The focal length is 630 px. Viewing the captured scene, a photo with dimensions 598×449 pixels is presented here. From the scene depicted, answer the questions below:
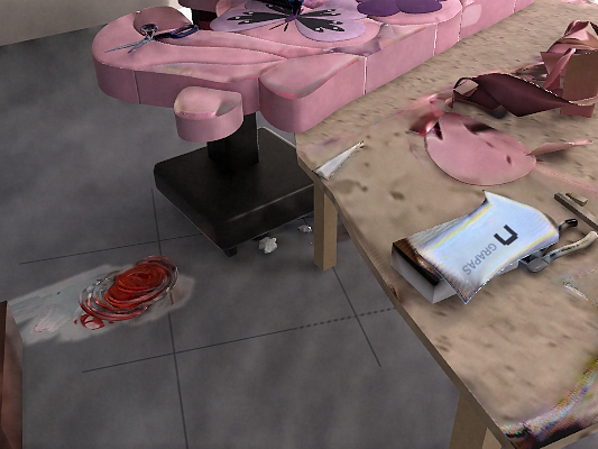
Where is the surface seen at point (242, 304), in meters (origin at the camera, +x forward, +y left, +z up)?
(2.213, 0.197, -0.282)

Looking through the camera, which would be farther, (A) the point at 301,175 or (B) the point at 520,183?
(A) the point at 301,175

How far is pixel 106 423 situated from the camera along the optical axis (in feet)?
5.973

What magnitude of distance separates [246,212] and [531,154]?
4.402ft

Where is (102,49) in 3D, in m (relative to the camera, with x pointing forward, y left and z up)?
(1.335, 0.415, 0.369)

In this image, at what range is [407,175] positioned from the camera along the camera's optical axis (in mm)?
1069

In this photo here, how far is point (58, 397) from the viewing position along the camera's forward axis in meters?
1.899

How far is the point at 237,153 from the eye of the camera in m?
2.485

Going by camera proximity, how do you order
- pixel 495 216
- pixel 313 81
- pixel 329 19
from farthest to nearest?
1. pixel 329 19
2. pixel 313 81
3. pixel 495 216

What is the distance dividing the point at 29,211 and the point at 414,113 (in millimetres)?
2007

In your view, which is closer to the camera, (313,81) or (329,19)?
(313,81)

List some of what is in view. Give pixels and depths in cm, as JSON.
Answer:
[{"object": "white box", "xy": [526, 231], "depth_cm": 86.3}, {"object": "red-orange cord coil", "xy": [141, 276], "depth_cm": 221.2}, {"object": "white tapered strip", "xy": [330, 168], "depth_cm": 108.3}, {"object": "dark handled scissors", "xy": [147, 39], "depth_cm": 135.2}, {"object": "pliers", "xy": [534, 267], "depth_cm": 85.2}]

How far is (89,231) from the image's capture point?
8.464ft

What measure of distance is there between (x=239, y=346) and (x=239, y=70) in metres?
1.073

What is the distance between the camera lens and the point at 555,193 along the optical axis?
999mm

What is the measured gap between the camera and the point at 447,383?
1913 mm

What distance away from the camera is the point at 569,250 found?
879mm

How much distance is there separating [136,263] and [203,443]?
835 millimetres
